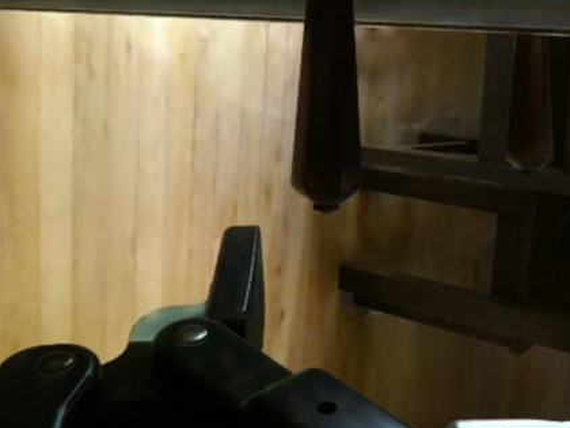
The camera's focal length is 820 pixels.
The depth of point (x=338, y=33) minus the depth of point (x=160, y=321) comes out to 9 centimetres.
The depth of point (x=308, y=84) minus the depth of point (x=171, y=360) comes out to 11 centimetres.
The depth of point (x=460, y=12) minus the depth of point (x=353, y=76) comes out to 4 centimetres.
The camera's distance to point (x=319, y=124) comes out to 22 centimetres.
Measured in 3D, the distance from point (x=319, y=124) to point (x=308, y=84) is 1 centimetre.
